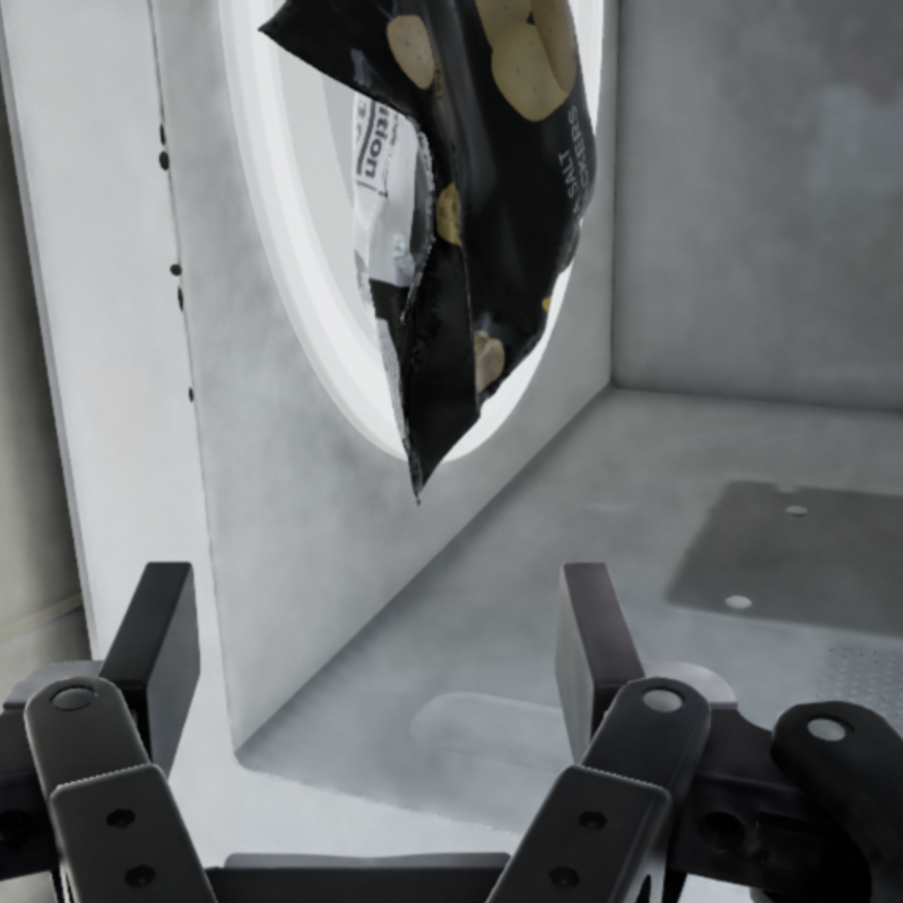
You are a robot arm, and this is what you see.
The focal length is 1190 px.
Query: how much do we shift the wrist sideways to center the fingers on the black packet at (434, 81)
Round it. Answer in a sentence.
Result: The left/right gap between the gripper fingers and the black packet measures 1 cm to the right.
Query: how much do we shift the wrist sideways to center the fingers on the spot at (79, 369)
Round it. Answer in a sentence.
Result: The left/right gap between the gripper fingers and the spot at (79, 369) measures 7 cm to the left.
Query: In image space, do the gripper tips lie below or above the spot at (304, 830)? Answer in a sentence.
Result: In the camera image, the gripper tips are above the spot at (304, 830).
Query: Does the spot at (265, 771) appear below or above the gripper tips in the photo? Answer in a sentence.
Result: The spot at (265, 771) appears below the gripper tips in the photo.
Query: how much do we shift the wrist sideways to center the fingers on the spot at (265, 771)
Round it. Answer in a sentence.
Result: The left/right gap between the gripper fingers and the spot at (265, 771) measures 3 cm to the left.
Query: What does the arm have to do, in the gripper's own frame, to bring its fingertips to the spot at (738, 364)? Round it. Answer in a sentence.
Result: Measured from the fingertips in the gripper's own frame, the spot at (738, 364) lies 16 cm to the right, 7 cm down and 36 cm forward.
